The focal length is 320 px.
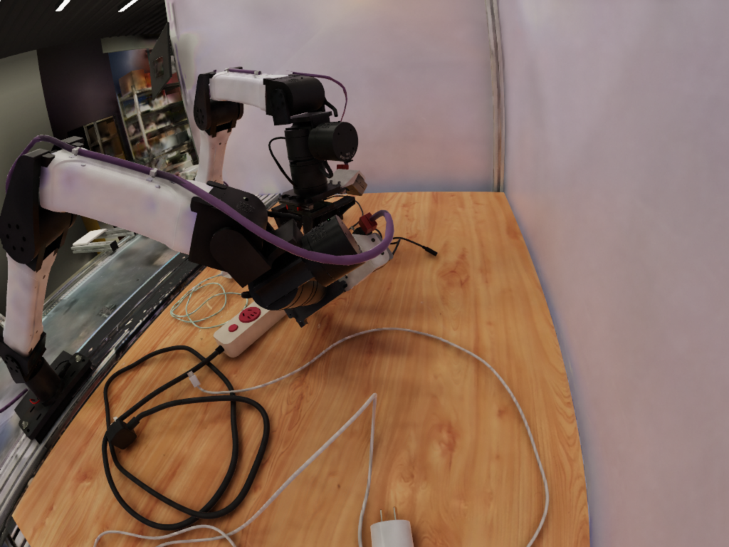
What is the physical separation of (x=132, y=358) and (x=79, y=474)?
23.7 centimetres

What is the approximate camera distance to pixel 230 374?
41.7 cm

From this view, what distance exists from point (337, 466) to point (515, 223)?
632 millimetres

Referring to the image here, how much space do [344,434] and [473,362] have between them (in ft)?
0.599

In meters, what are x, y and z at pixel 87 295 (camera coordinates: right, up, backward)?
(-0.774, -0.063, -0.668)

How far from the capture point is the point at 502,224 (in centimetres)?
68.8

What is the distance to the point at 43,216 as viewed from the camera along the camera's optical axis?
0.212m

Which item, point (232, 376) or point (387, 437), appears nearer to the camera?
point (387, 437)

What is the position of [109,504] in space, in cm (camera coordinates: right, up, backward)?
(-31.1, -28.2, -23.2)

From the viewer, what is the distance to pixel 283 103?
0.404 meters

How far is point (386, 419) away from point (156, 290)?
602 millimetres

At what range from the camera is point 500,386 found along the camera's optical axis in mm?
347

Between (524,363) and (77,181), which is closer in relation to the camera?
(77,181)

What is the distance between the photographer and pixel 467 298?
49.3 cm

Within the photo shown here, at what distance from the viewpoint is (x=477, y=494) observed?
24.4cm

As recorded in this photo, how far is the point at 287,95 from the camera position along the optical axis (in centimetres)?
39.9

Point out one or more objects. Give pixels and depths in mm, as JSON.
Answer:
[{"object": "white plug", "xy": [396, 533], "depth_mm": 201}, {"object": "power strip cable", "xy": [232, 466], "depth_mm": 288}, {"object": "white power strip", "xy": [258, 318], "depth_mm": 471}, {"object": "round charger cable", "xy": [373, 395], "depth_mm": 264}]

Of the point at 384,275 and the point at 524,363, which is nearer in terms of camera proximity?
the point at 524,363
